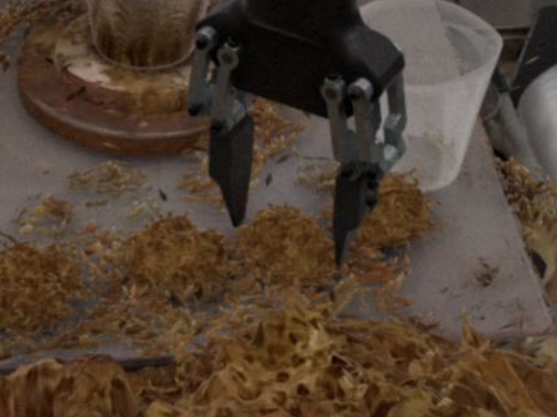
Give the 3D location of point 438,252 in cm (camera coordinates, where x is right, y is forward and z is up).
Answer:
(7.7, 111.6, -2.1)

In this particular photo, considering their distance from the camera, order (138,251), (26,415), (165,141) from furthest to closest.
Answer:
1. (165,141)
2. (138,251)
3. (26,415)

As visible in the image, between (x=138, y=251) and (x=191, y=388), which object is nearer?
(x=191, y=388)

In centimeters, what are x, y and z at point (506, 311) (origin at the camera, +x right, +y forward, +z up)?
(10.7, 108.5, -4.8)

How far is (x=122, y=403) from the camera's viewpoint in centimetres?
96.3

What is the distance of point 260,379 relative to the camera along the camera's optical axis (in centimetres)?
92.5

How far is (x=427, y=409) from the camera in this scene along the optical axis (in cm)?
84.3

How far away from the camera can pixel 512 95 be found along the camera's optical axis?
1.366 m

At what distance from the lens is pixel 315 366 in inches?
36.53

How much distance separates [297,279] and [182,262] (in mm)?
55

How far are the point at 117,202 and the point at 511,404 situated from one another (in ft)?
0.941

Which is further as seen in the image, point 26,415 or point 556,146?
point 556,146

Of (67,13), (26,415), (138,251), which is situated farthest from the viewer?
(67,13)

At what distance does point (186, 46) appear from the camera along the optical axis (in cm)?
118.5

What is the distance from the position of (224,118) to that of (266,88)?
0.031m

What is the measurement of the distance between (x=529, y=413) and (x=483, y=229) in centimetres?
28.3

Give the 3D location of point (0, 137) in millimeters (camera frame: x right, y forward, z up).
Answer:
(-141, 1173, 36)

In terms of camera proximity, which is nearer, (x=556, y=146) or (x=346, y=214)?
(x=346, y=214)

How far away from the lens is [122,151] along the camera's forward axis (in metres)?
1.162

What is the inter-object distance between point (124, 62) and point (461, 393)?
35.8cm

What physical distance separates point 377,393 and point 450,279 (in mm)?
238

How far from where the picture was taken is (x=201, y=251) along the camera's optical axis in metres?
1.075

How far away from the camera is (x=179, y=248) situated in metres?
1.066
